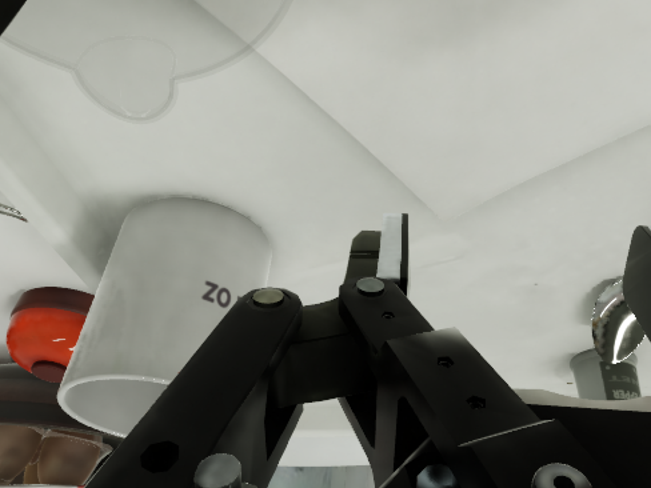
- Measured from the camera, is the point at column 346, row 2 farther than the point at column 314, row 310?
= yes
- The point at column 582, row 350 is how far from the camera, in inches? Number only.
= 16.4
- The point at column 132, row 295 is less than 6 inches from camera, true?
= no
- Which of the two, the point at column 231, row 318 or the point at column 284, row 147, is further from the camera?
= point at column 284, row 147
